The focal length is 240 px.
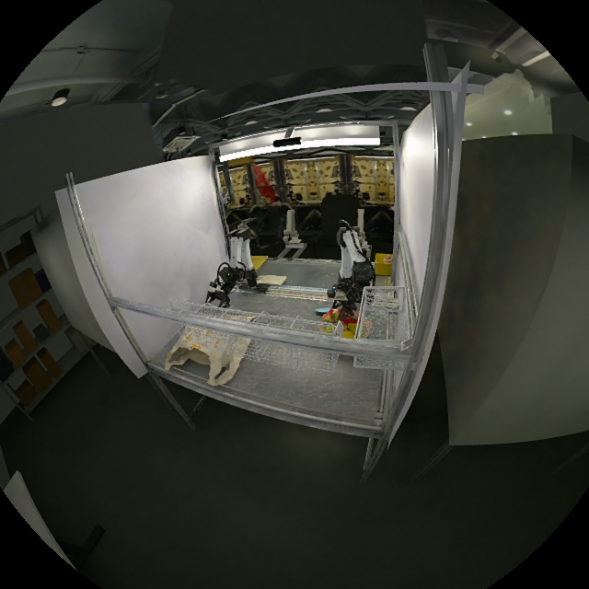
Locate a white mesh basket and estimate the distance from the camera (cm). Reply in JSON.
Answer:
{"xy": [390, 341], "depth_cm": 54.4}

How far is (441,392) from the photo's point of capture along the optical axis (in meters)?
1.516

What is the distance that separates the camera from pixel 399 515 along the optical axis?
0.850 metres

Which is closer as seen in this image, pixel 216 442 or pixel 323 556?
pixel 323 556

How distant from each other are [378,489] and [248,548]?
819mm

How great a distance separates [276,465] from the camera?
49.28 inches

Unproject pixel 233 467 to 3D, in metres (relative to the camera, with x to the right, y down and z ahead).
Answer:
(-0.392, 1.105, 1.245)

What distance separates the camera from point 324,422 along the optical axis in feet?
2.591

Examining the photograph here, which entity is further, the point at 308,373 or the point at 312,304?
the point at 312,304

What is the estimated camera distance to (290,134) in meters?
1.149

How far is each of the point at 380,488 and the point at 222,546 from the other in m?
0.974

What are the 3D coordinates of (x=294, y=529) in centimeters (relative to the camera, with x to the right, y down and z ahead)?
(-0.3, 128.2, 87.8)

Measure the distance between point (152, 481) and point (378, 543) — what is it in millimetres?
1454

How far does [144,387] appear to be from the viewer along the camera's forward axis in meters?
1.834

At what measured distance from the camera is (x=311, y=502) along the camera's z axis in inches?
40.04

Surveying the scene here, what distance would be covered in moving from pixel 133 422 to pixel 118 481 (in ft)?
1.807

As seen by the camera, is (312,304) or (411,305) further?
(312,304)

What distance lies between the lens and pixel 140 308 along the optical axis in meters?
0.785
